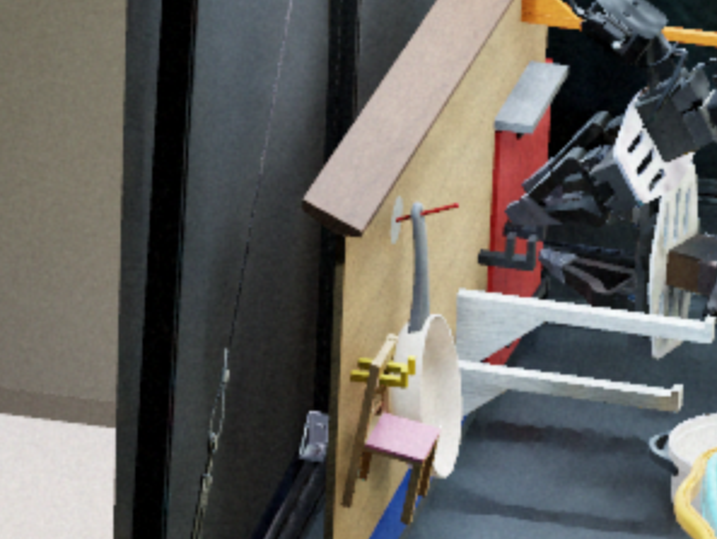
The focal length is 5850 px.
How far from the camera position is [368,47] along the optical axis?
446.2 cm

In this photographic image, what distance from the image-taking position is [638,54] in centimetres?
400.1

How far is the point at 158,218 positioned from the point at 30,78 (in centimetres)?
241.2

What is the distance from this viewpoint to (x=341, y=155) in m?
4.04

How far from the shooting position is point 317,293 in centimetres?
437.8

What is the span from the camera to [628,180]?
3.98m

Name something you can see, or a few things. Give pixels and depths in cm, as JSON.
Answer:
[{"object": "chair", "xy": [389, 431], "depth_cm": 407.0}]

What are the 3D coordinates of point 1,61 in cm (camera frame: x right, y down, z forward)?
(-37.3, -21.7, 611.5)

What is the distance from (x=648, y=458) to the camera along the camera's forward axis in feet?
14.66

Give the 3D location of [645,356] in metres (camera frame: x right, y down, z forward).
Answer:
(0.219, 0.066, 4.465)

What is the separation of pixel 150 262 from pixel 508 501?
0.72 meters

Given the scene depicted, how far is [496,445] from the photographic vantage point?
4.48 metres

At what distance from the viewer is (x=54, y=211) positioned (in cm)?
616.9
